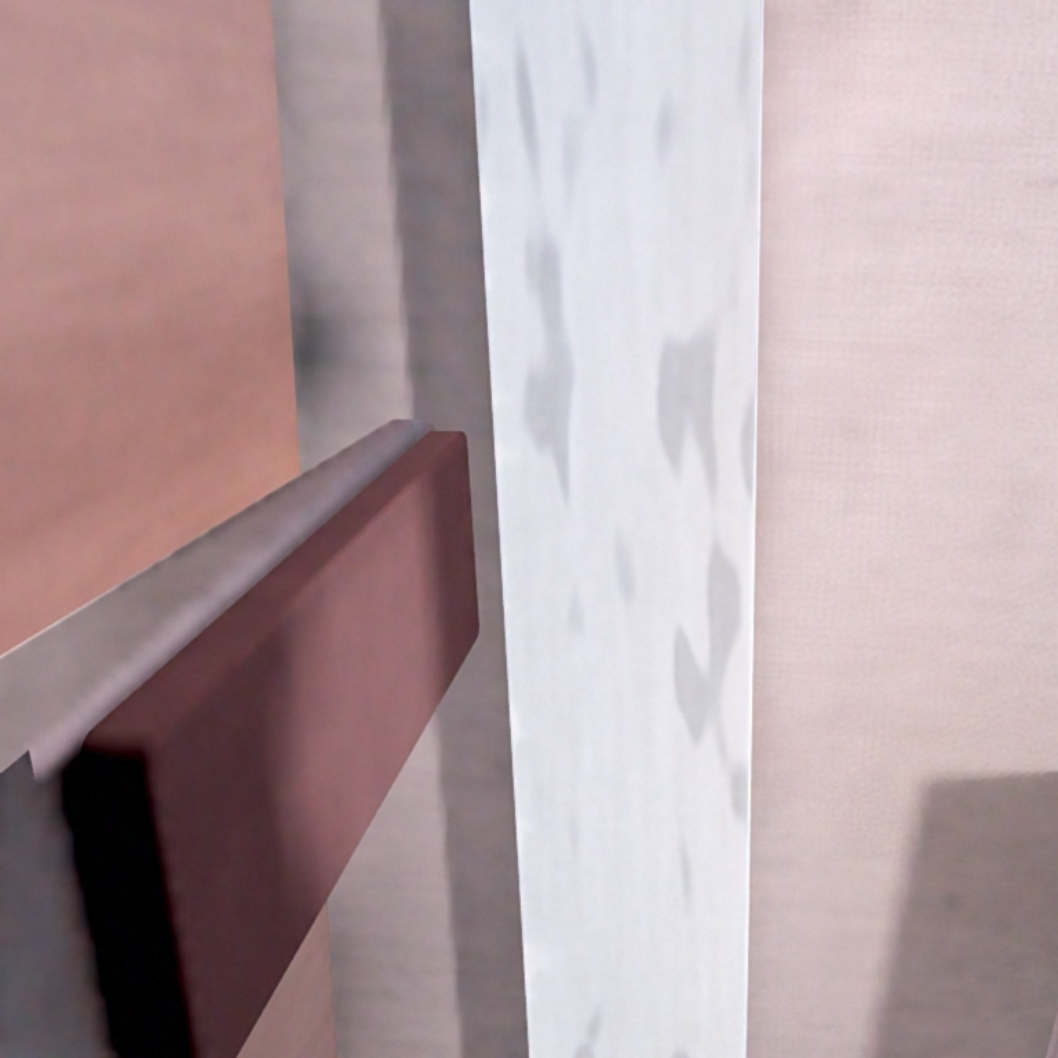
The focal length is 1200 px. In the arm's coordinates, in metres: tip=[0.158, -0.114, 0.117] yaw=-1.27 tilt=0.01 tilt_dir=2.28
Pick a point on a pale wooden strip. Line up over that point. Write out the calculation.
Pale wooden strip: at (652, 875)
Going straight down, the gripper lands at: (775, 333)
Gap right in the picture ≈ -0.021 m
Gap up in the picture ≈ -0.098 m
Picture right, in the arm's axes = (cos(yaw), sin(yaw)) = (cos(-1.27), sin(-1.27)) = (0.296, -0.955)
Picture up, in the arm's axes = (-sin(yaw), cos(yaw)) = (0.955, 0.296)
Move = gap right × picture right + gap up × picture up = -0.021 × (0.296, -0.955) + (-0.098) × (0.955, 0.296) = (-0.100, -0.009) m
Goal = tip + move = (0.158, -0.114) + (-0.100, -0.009) = (0.058, -0.123) m
Distance to move = √((-0.100)² + (-0.009)²) = 0.100 m
Lined up to begin with (within 0.02 m)? 0.100 ≥ 0.02, so no
